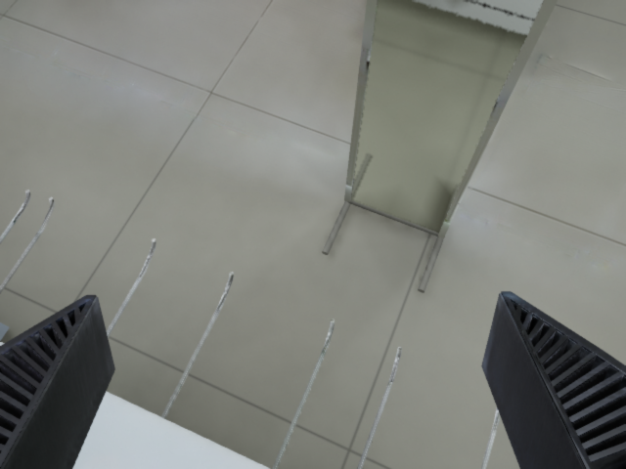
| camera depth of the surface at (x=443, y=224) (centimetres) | 152 |
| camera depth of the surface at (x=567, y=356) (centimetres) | 13 |
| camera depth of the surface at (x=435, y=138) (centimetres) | 123 |
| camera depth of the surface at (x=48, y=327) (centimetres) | 14 |
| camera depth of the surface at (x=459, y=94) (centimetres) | 108 |
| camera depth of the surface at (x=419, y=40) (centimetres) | 101 |
